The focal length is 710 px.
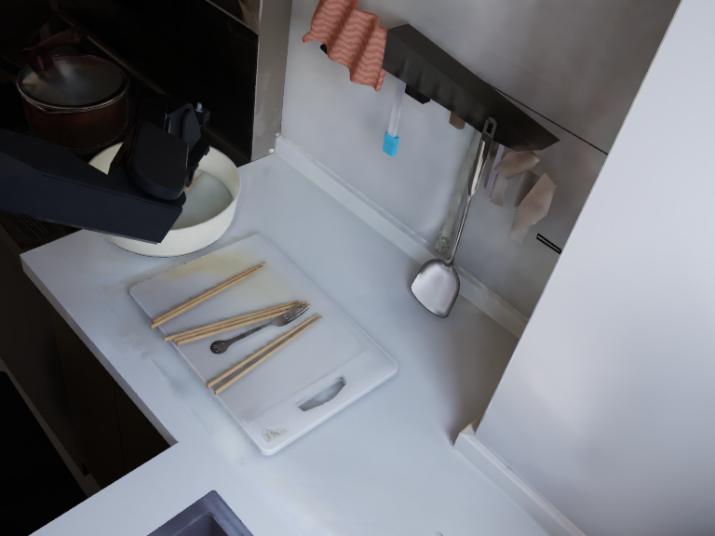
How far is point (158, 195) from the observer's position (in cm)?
94.3

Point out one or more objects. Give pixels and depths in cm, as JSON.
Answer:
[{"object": "white cutting board", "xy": [280, 383], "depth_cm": 112.1}, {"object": "silver hanging spatula", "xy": [440, 280], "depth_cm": 128.6}, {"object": "chopstick", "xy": [291, 330], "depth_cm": 119.6}, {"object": "brown pot", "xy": [61, 132], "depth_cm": 136.7}]

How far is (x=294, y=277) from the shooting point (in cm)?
129.6

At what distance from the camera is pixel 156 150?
1002mm

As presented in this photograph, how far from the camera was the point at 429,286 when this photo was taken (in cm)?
130.1

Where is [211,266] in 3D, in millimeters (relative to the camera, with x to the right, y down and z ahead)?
(-262, -3, 1284)

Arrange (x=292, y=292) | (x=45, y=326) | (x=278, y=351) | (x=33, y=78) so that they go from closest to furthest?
1. (x=278, y=351)
2. (x=292, y=292)
3. (x=33, y=78)
4. (x=45, y=326)

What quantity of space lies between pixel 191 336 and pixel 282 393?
181 mm

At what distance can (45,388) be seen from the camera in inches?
68.53

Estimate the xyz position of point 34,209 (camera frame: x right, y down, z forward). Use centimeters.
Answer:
(-39.1, -7.1, 86.4)

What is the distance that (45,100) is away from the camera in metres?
1.328

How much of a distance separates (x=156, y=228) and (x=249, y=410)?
1.013 feet

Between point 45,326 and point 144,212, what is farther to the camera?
point 45,326

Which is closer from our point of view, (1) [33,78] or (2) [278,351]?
(2) [278,351]

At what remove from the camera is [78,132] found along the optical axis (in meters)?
1.372

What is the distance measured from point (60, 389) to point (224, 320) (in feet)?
2.110

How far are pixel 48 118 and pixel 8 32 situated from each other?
13.16 inches

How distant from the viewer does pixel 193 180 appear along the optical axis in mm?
1433
